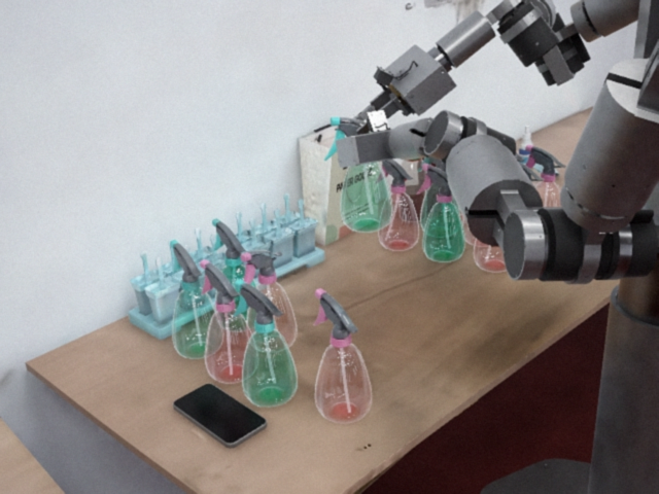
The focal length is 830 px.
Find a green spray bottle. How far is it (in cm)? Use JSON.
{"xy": [445, 223], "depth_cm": 167.7}
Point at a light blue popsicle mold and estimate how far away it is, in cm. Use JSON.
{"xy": [311, 257], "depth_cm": 172.2}
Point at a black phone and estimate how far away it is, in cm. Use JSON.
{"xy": [229, 416], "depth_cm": 127.8}
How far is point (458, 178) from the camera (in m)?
0.977
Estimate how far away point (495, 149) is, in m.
0.980
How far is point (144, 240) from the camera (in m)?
1.576
